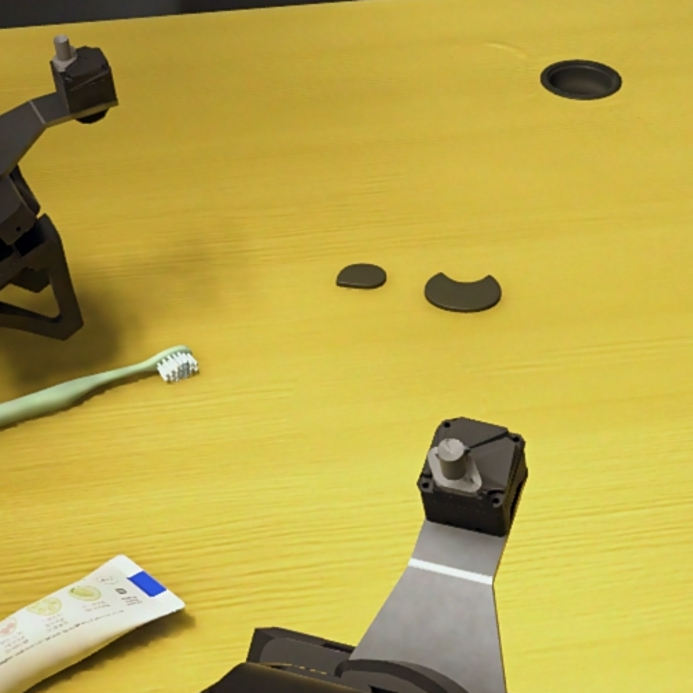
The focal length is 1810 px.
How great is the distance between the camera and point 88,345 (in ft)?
3.336

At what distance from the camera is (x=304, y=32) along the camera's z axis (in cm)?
132.6

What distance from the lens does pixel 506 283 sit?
106.6cm

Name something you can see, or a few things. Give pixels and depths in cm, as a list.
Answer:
- black crescent [461,296]: 104.9 cm
- light green toothbrush [180,363]: 98.4 cm
- white toothpaste tube [131,598]: 82.7 cm

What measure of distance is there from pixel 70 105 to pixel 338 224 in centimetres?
26.0

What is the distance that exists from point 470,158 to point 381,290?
16.3 centimetres

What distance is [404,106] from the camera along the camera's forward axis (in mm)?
1237

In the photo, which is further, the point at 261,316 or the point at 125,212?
the point at 125,212

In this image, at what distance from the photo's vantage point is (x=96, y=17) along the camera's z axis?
5.535 feet

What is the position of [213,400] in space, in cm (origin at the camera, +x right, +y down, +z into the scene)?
(-7.1, 2.9, 97.7)

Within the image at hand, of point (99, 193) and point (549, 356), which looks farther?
point (99, 193)

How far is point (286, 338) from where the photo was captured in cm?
102.2

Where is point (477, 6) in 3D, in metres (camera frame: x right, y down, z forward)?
(0.099, -0.256, 1.362)

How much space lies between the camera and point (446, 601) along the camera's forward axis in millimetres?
520

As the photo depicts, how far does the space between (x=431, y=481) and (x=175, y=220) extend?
2.060 ft

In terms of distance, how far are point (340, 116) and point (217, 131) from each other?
0.276 ft

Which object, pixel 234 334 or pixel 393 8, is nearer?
pixel 234 334

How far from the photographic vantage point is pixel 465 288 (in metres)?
1.056
